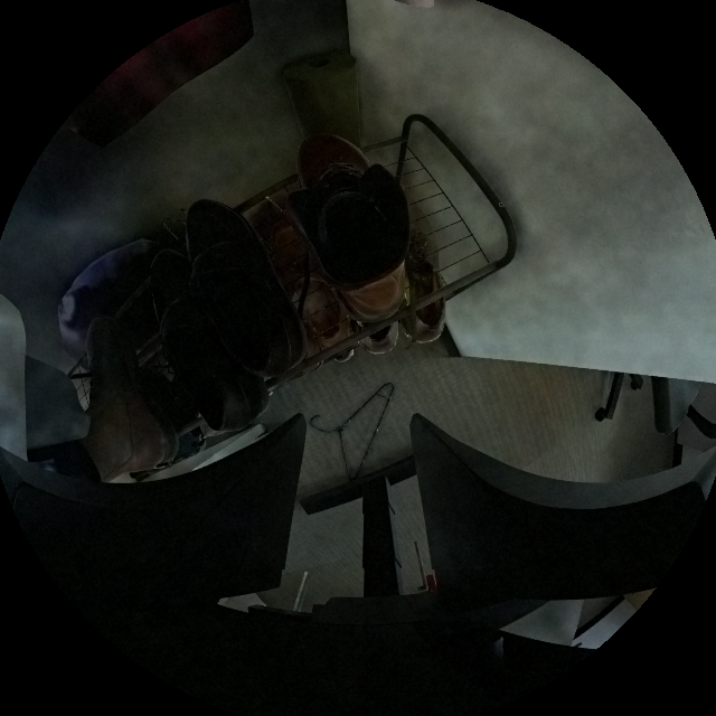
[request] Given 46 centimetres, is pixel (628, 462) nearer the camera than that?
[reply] No.
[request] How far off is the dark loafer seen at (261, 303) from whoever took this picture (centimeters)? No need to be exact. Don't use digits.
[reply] Twenty-six centimetres.
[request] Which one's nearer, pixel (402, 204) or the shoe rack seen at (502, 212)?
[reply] Pixel (402, 204).
